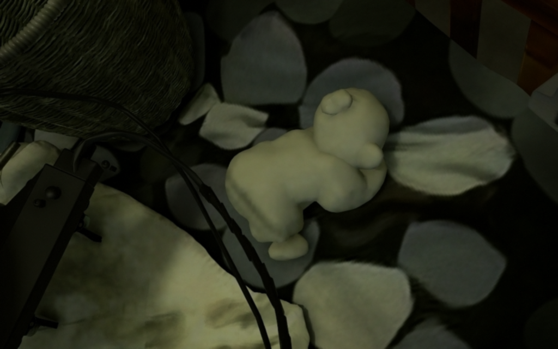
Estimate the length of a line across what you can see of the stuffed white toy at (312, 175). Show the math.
Real size ≈ 15.1 cm
Edges: (247, 219), (388, 126)
Apparent size = √((388 - 247)² + (219 - 126)²) = 169 px
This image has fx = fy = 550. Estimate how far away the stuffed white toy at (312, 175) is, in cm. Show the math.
Distance = focal length × real size / apparent size = 550 × 15.1 / 169 = 49.1 cm
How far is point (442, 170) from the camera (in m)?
0.519
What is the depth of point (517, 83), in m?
0.603
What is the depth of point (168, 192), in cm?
59.6
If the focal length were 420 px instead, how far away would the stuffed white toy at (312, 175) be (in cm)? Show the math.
Distance = focal length × real size / apparent size = 420 × 15.1 / 169 = 37.5 cm
